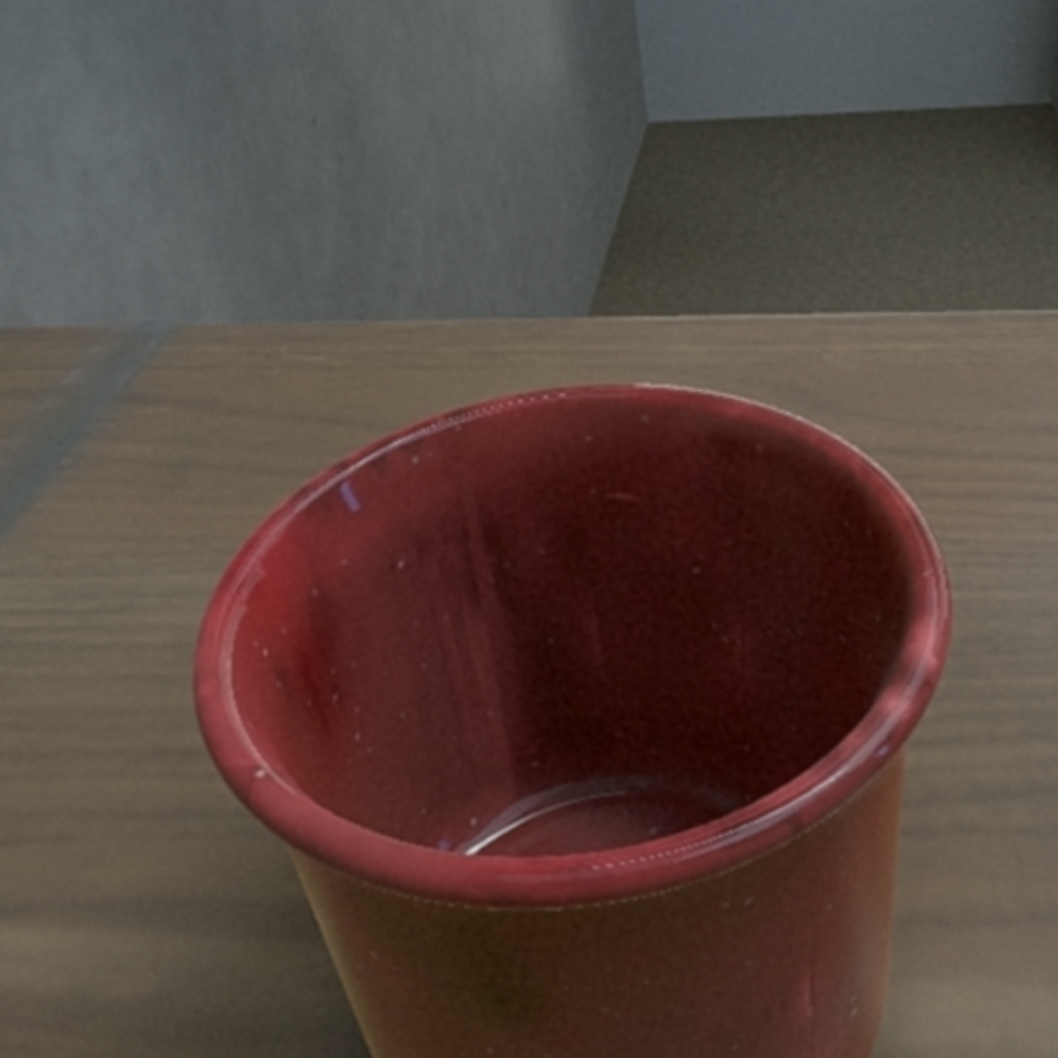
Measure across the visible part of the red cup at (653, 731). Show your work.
Actual span ≈ 7.6 cm
Edge pixels: (200, 731), (914, 731)
Span in pixels = 914 - 200 = 714 px
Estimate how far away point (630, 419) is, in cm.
18.7
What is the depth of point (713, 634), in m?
0.20
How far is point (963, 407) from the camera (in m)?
0.32
